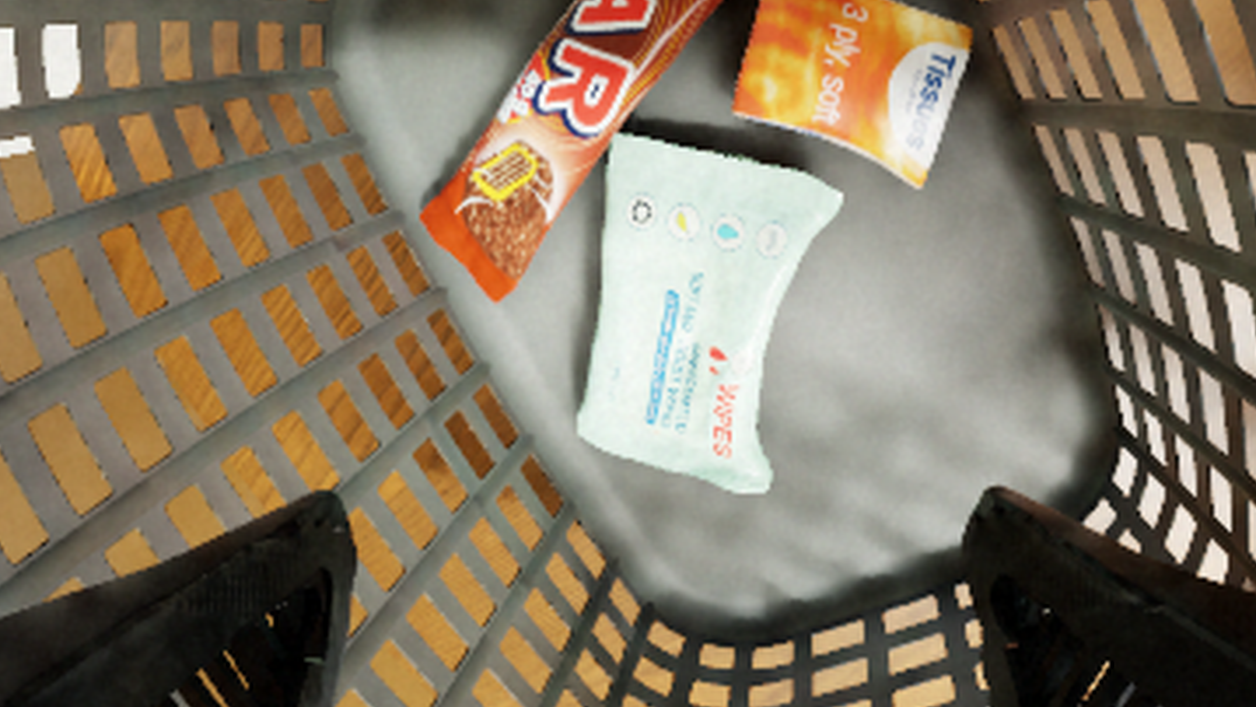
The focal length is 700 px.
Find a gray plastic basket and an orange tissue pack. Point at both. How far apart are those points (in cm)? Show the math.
Gray plastic basket: pixel (886, 474), depth ≈ 28.5 cm
Orange tissue pack: pixel (795, 68), depth ≈ 21.7 cm
Offset in the image plane ≈ 16.0 cm
Depth offset = 28.5 - 21.7 = 6.8 cm
Straight-line distance = √(offset in the image plane² + depth offset²) = √(16.0² + 6.8²) = 17.4 cm
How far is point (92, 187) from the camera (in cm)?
35.0
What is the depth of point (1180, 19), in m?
0.110
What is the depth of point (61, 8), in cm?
13.3
